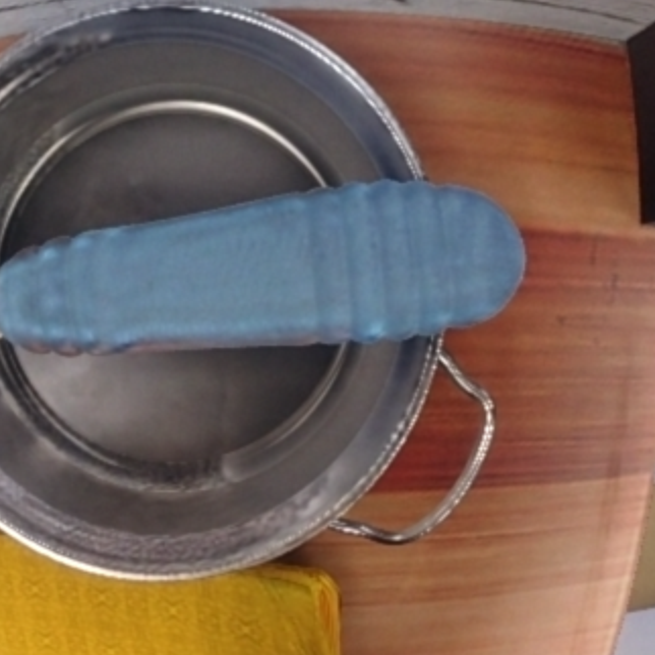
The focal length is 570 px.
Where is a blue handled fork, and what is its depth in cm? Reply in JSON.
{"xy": [348, 289], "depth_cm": 7.8}
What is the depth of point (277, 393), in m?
0.119
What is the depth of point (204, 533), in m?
0.098
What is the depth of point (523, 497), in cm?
12.5
